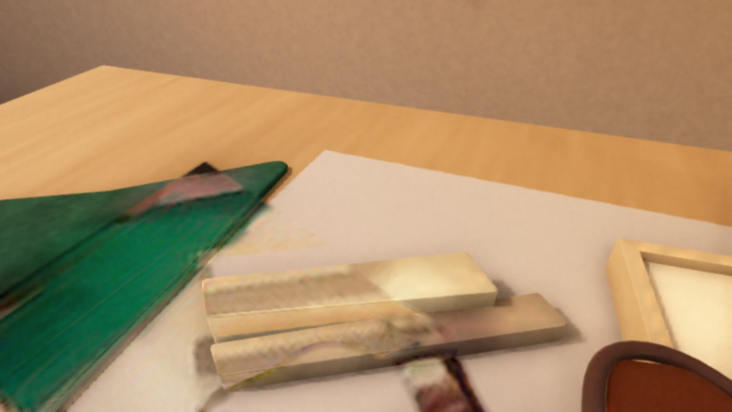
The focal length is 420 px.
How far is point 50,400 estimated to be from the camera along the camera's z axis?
13.1 centimetres

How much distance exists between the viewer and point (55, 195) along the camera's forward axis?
8.67 inches

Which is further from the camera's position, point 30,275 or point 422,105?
point 422,105

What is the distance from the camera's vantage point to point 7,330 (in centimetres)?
15.2

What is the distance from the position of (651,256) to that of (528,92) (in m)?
1.20

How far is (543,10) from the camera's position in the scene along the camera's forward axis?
3.669 feet

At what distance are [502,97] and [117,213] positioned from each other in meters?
1.25

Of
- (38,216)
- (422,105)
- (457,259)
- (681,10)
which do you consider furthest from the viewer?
(422,105)

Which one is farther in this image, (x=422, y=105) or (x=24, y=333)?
(x=422, y=105)

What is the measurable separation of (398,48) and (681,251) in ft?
4.09

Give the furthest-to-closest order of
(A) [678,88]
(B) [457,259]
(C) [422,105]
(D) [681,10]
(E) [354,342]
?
(C) [422,105] → (A) [678,88] → (D) [681,10] → (B) [457,259] → (E) [354,342]

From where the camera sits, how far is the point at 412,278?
15.4cm

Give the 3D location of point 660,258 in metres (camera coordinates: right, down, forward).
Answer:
(0.116, 0.021, 0.166)

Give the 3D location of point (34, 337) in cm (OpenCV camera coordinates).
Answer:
(-11.8, 4.7, 15.0)

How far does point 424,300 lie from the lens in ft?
0.49

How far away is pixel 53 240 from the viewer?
0.629 feet

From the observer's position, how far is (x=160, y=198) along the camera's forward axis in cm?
21.8

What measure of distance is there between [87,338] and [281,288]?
0.07m

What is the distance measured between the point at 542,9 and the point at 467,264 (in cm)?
118.1

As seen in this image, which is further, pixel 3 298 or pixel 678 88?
pixel 678 88

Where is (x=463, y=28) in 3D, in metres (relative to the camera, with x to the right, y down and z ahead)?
(0.280, -0.510, 1.208)

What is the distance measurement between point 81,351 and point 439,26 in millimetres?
1264

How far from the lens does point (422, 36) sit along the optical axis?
126.0cm
